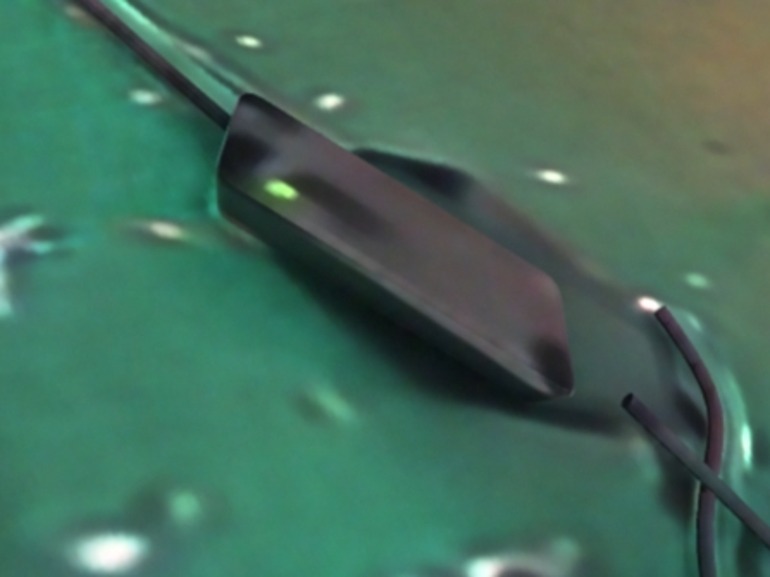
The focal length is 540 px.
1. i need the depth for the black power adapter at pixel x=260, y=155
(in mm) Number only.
182
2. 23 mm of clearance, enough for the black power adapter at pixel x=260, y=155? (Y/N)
N
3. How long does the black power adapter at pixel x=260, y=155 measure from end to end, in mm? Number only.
143
